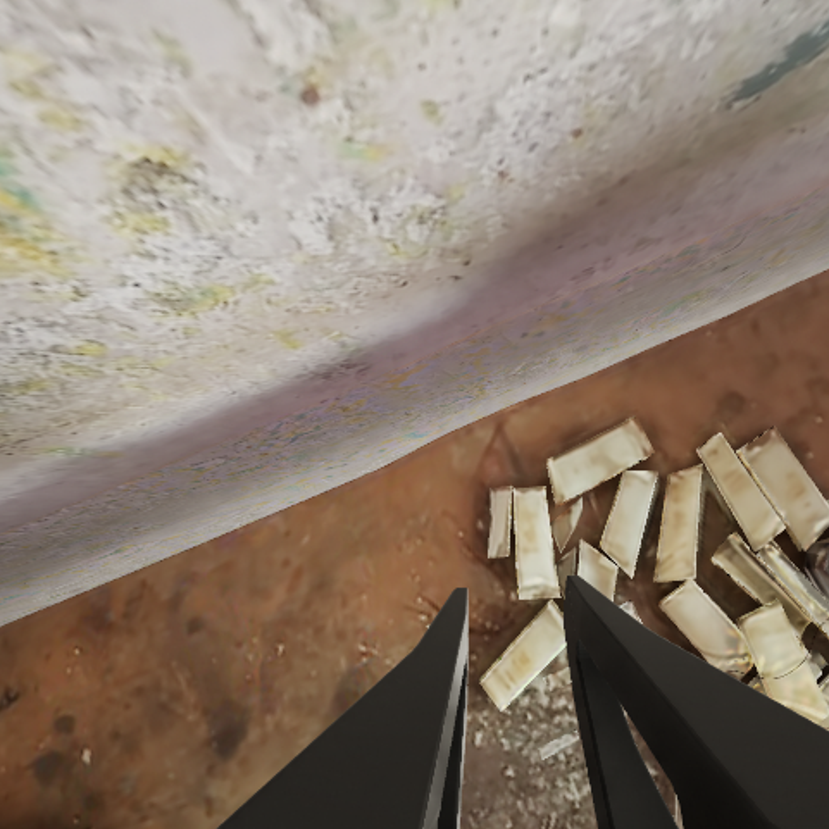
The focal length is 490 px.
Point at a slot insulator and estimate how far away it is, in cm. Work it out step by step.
Location: (528, 528)
Edge pixels: (533, 487), (538, 597)
Span in the image = √((538 - 533)² + (597 - 487)²) = 110 px
True span ≈ 4.0 cm
Depth = focal length · true span / span in the image = 490 · 4.0 / 110 = 17.8 cm
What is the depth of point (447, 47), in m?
0.117
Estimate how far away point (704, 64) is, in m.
0.153
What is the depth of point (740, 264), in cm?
34.7
